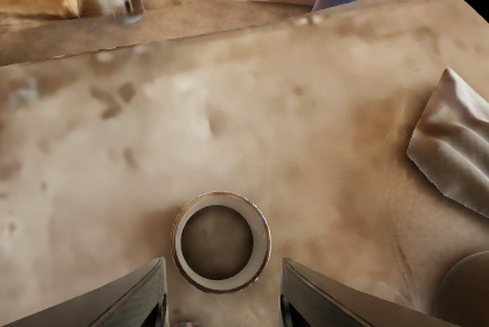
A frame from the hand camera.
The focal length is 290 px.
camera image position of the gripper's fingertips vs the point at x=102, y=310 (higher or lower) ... higher
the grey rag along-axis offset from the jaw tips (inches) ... 5
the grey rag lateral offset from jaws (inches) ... 8 to the right
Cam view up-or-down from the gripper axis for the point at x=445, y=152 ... up
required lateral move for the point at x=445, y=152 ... right
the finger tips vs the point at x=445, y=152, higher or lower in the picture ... lower
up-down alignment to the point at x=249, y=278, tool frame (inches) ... 2 down
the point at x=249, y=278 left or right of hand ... right
